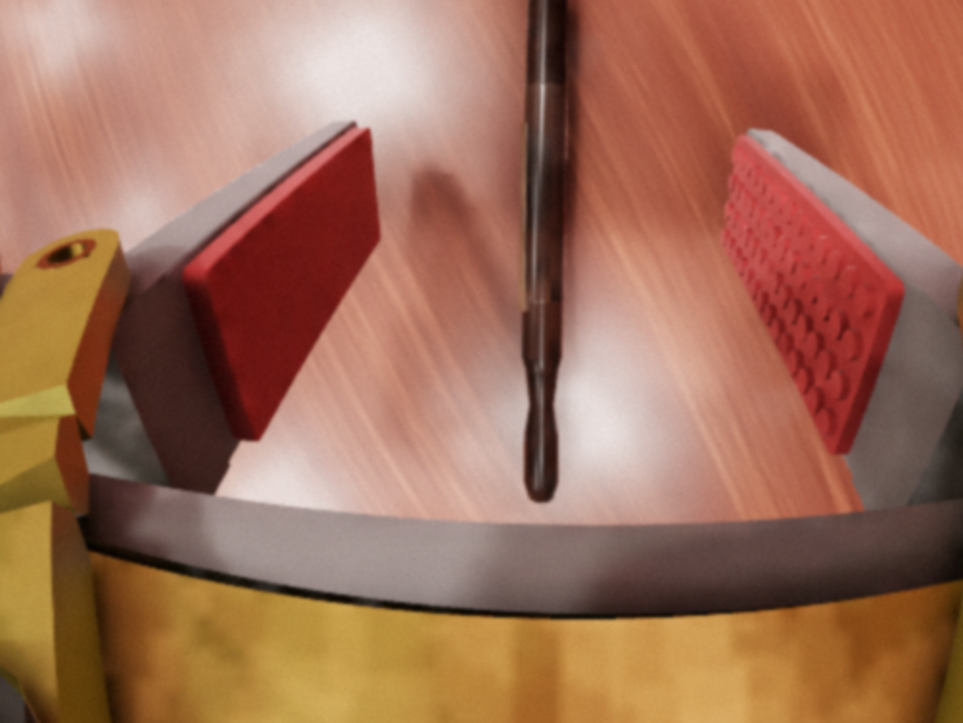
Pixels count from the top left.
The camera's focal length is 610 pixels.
need to line the fingers up with pixel column 284, row 48, which way, left or right? Tell me briefly.
I'm going with left.
How far should I advance the hand so its fingertips are level with the black pen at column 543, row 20 in millimeters? Tell me briefly.
Roughly 22 mm ahead of the tips.
how far should the hand go to the side and up or down to be in front of the black pen
Answer in millimeters. Tell me briefly.
2 mm to the left and 27 mm up, roughly.
